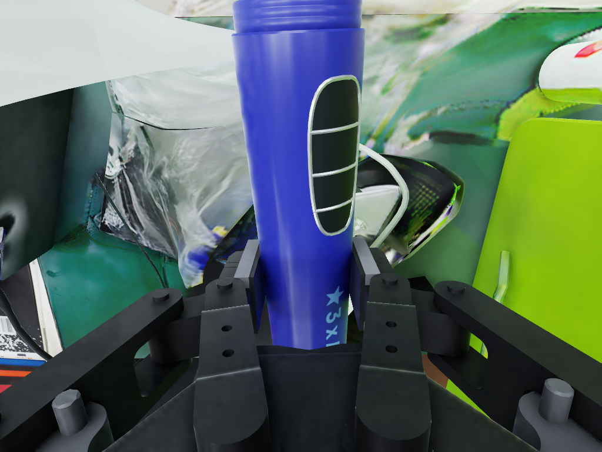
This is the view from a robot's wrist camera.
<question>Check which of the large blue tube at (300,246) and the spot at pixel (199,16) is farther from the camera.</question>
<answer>That would be the spot at pixel (199,16).</answer>
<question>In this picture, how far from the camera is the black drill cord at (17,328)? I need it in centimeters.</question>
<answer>Its depth is about 38.9 cm.</answer>
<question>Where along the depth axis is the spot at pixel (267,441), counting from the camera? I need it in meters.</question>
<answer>I'd estimate 0.061 m.</answer>
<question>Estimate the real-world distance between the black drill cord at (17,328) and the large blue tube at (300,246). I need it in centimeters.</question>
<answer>Looks like 40.8 cm.</answer>
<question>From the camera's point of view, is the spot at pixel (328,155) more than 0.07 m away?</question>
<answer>Yes</answer>
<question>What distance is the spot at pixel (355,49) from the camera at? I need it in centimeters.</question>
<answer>Maybe 10.4 cm.</answer>
